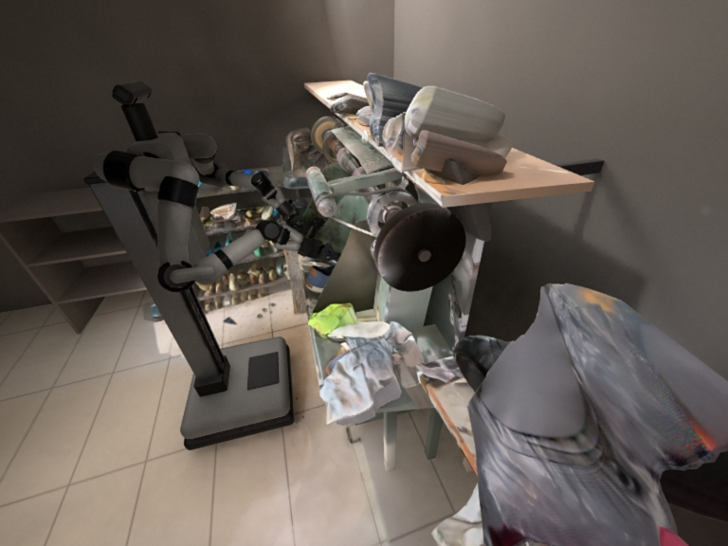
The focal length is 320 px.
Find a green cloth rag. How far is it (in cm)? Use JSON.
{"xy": [324, 326], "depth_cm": 103.8}
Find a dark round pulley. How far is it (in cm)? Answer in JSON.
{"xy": [405, 276], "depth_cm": 66.6}
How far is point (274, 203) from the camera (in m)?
1.264
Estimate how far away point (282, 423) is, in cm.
146.9
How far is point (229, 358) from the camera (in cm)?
165.9
